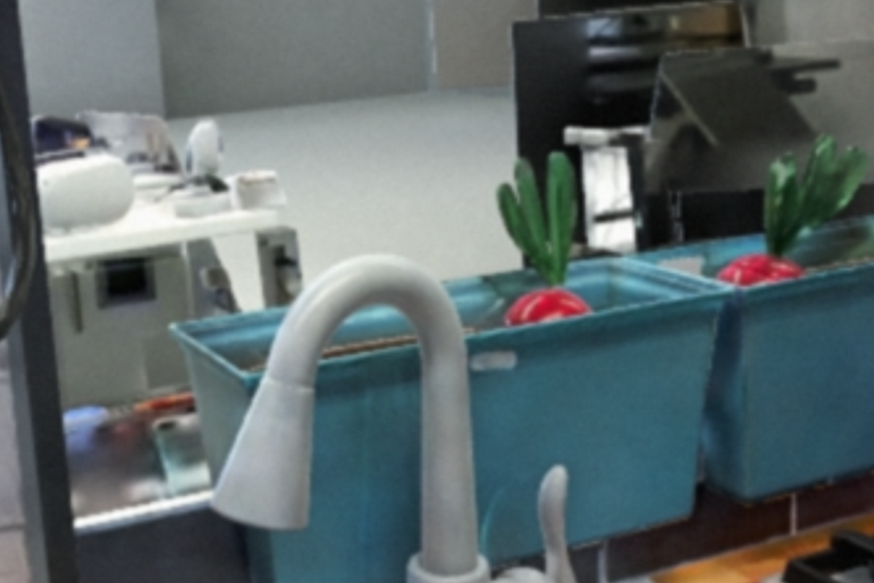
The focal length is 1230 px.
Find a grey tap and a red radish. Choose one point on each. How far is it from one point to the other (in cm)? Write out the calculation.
Grey tap: at (250, 489), depth ≈ 45.5 cm
Red radish: at (560, 179), depth ≈ 63.1 cm
Difference across the image ≈ 20.0 cm
Depth difference = 63.1 − 45.5 = 17.6 cm
Straight-line distance = √(difference across the image² + depth difference²) = √(20.0² + 17.6²) = 26.6 cm
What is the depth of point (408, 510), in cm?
56.1
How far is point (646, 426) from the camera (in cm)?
60.6
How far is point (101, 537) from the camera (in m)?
0.542
